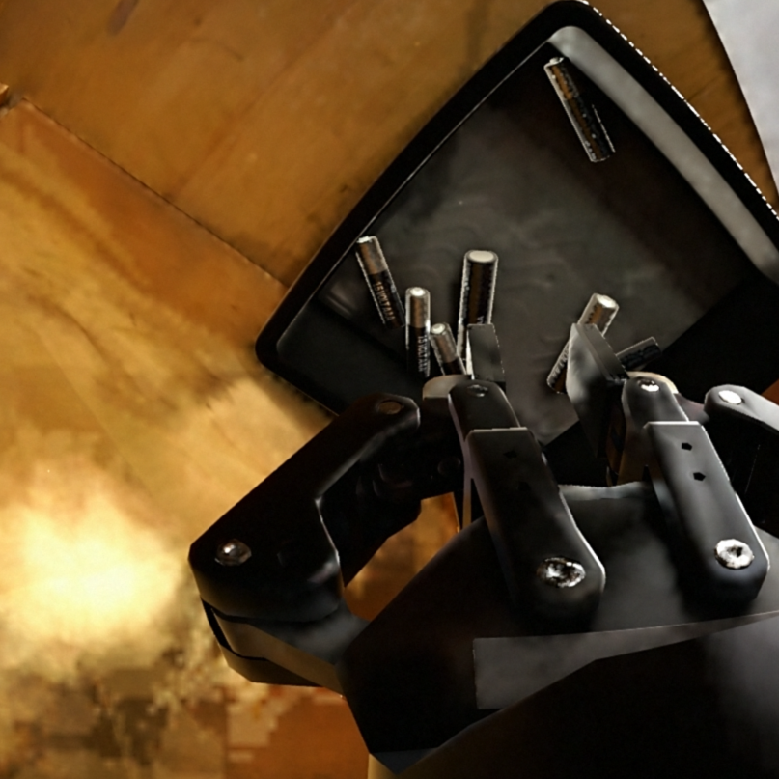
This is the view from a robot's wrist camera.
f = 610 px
How far should you strafe to line up with the spot at pixel (244,57)?
(a) 4 in to the left (b) 4 in to the right
a
Looking at the wrist feed, should the fingers be moved up or down to point at the spot at pixel (244,57)?
(a) up (b) down
a
Tell me how far the end effector's fingertips are from the battery at (483,272).
(a) 5 in (b) 3 in (c) 1 in (d) 2 in
b
